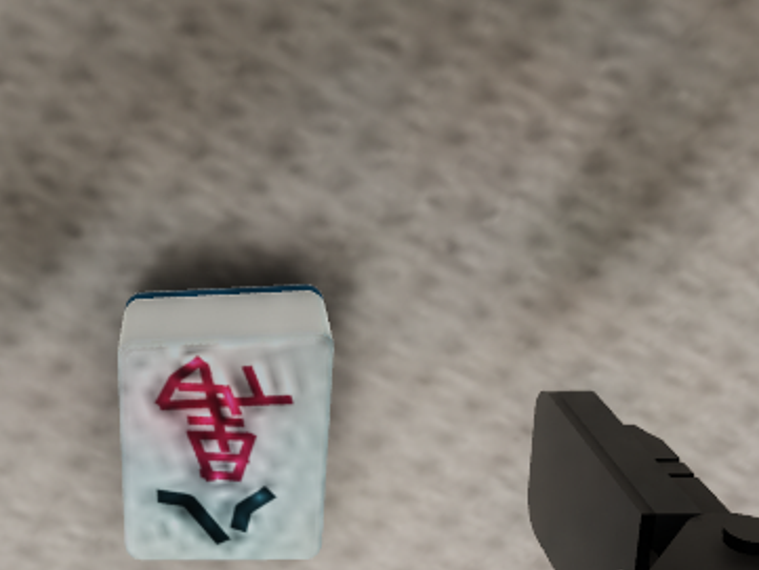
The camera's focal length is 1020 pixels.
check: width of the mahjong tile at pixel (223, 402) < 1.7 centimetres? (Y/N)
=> N.
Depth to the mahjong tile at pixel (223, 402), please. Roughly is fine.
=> 0.16 metres.
